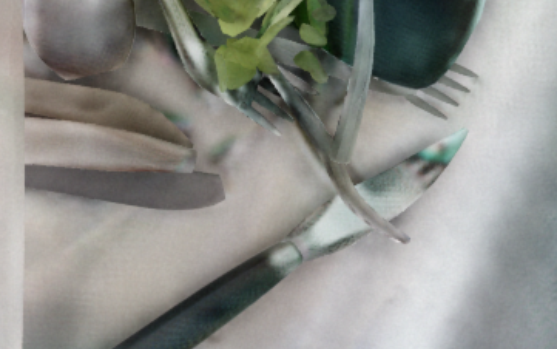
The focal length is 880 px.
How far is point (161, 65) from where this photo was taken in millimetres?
293

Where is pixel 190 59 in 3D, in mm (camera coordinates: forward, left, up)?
(276, 28, 36)

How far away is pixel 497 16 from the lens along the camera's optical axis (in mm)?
323

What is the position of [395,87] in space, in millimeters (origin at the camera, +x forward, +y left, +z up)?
(322, -42, 32)

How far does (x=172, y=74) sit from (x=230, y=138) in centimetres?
3.1

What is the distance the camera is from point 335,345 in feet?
1.16

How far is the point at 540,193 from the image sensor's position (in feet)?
1.07

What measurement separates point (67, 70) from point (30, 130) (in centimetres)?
2.2

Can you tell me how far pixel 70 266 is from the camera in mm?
305

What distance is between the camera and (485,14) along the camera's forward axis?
323mm

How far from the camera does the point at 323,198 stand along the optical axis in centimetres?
32.9

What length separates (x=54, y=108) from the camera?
0.27m

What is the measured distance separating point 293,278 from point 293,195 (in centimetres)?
3.4

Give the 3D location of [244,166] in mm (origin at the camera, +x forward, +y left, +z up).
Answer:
(314, 12, 3)

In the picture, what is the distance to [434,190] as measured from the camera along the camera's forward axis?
339 mm
